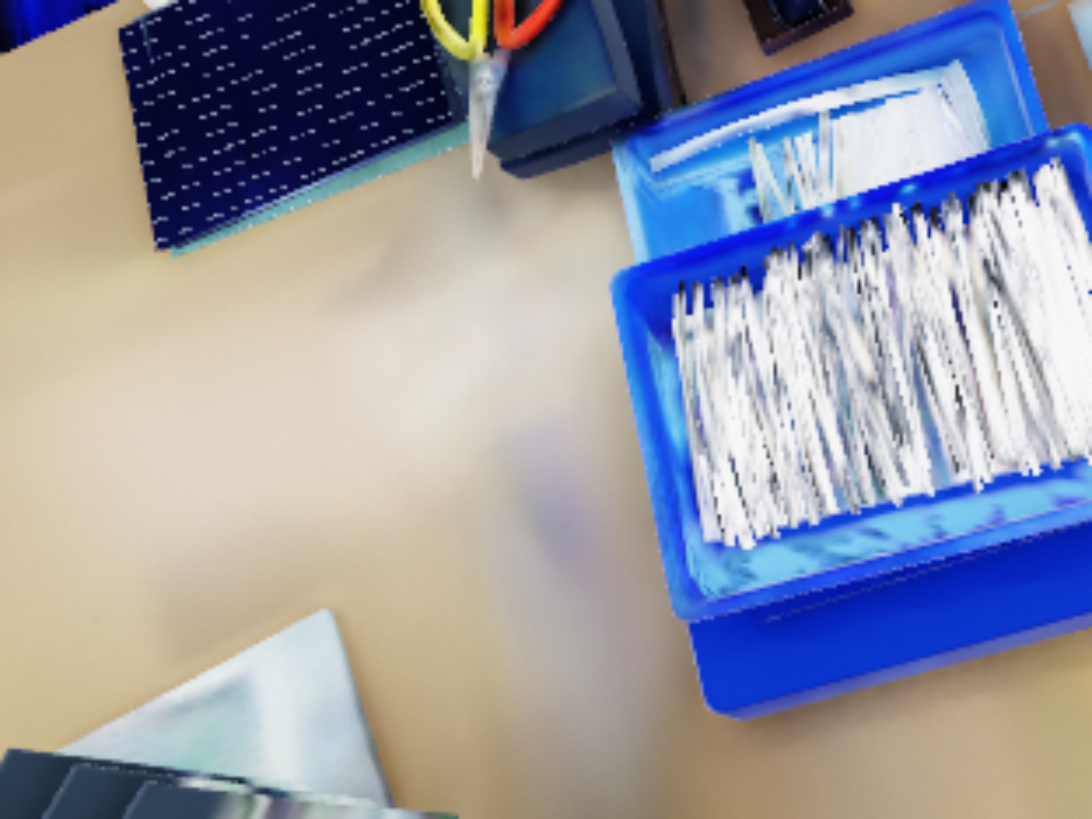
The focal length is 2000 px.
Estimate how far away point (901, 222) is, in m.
1.291
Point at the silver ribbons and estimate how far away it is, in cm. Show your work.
Location: (1027, 390)
Edges: (873, 217), (933, 493)
Span in pixels = sqrt((933 - 873)^2 + (493 - 217)^2) = 282 px
Physical span: about 18.2 cm
Depth = focal length * physical span / span in pixels = 2000 * 18.2 / 282 = 129.1 cm
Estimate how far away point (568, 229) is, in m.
1.486
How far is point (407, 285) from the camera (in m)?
1.529
